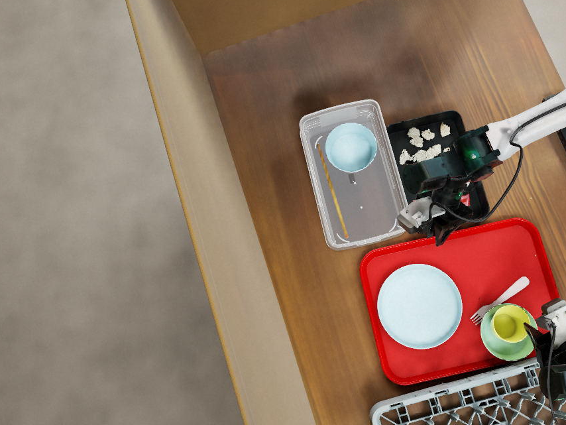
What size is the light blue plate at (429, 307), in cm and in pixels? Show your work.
Physical span ≈ 18.5 cm
Edge pixels: (389, 275), (450, 336)
Span in the image = sqrt((450 - 389)^2 + (336 - 275)^2) = 86 px
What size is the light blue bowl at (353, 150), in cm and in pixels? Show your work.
Physical span ≈ 11.7 cm
Edge pixels: (333, 165), (369, 129)
Span in the image = sqrt((369 - 333)^2 + (165 - 129)^2) = 51 px
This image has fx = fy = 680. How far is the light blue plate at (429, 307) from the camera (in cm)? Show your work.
Distance = focal length * physical span / span in the image = 680 * 18.5 / 86 = 146.3 cm
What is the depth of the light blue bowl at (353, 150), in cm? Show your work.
Distance = focal length * physical span / span in the image = 680 * 11.7 / 51 = 156.0 cm
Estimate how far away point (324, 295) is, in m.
1.543
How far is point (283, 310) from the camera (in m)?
1.541
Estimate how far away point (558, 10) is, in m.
2.504
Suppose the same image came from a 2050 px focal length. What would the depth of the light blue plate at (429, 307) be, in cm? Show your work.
Distance = focal length * physical span / span in the image = 2050 * 18.5 / 86 = 441.0 cm
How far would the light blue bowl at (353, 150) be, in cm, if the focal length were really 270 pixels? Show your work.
Distance = focal length * physical span / span in the image = 270 * 11.7 / 51 = 61.9 cm
